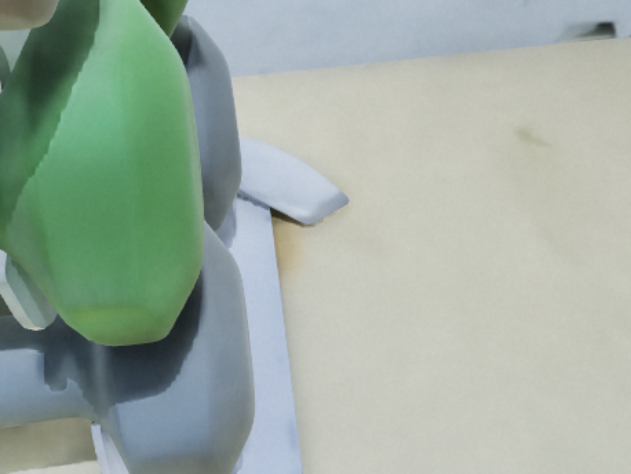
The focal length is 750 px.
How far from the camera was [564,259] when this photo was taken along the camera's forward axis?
0.387 meters

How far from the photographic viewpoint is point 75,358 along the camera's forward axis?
243 millimetres

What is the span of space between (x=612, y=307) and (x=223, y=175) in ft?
0.666

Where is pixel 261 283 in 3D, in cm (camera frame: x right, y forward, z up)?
(-2.7, 37.1, -2.2)

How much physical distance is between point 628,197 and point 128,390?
11.94 inches

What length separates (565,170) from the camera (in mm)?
424

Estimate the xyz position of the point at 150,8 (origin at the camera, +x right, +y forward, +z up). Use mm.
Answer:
(-53, 238, 73)

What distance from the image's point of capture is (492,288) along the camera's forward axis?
0.377m

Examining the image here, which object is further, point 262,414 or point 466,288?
point 466,288

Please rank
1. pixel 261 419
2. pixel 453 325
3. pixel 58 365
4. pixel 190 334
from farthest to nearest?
pixel 453 325 > pixel 261 419 > pixel 58 365 > pixel 190 334

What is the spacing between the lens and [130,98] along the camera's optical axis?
148 mm

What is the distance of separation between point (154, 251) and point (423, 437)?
0.692 ft

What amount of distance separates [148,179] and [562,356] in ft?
0.860

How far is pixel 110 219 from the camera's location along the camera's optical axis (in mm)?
148

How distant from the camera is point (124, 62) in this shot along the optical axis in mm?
149

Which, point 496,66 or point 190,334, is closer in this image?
point 190,334

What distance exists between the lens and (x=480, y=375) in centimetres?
34.9
